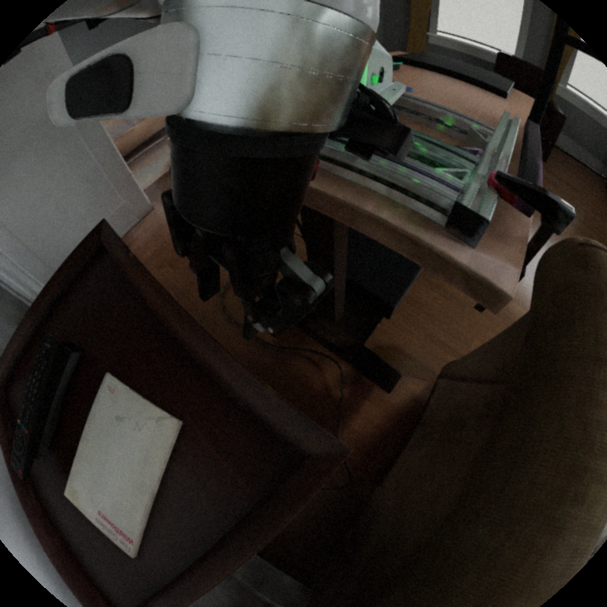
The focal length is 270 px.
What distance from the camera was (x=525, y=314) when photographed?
399 millimetres

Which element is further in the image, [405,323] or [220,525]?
[405,323]

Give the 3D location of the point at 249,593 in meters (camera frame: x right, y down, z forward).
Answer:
(-0.145, 0.778, 0.389)

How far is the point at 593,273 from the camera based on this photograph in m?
0.199

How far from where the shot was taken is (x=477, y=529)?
0.149 m

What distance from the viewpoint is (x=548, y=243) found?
1.040 metres

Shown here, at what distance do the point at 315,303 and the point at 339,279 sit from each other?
1.626 ft

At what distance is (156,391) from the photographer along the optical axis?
24.1cm

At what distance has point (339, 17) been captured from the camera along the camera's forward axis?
44 millimetres

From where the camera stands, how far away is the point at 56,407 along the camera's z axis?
0.729 ft

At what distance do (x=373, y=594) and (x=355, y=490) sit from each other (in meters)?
0.489

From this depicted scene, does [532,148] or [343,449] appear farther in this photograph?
[532,148]

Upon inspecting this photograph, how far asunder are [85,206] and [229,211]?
155.6 centimetres

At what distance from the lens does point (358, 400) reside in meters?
0.830

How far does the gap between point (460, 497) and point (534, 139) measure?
0.553 metres

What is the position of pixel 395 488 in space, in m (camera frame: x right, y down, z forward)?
(0.234, 0.469, 0.533)

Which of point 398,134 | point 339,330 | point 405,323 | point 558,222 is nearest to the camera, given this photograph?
point 398,134
